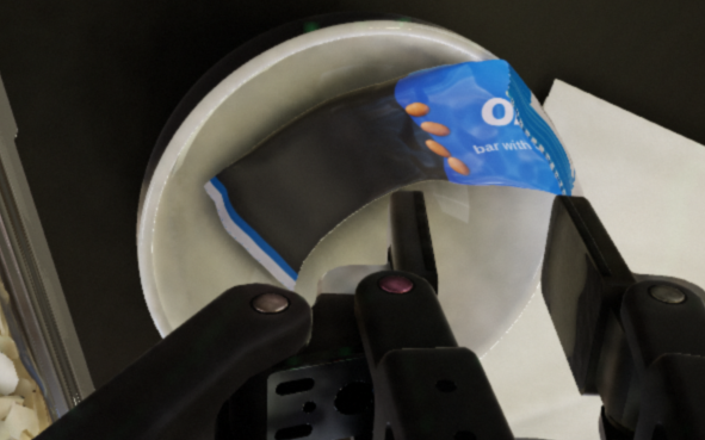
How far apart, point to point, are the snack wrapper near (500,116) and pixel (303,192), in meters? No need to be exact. 0.07 meters
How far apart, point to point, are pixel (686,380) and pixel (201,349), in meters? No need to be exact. 0.06 meters
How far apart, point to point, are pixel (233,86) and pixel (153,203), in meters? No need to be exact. 0.03 meters
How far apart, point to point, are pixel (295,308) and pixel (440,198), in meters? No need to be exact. 0.16 meters
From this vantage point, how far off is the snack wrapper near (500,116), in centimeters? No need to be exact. 23 centimeters
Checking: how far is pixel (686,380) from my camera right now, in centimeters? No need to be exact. 10 centimeters
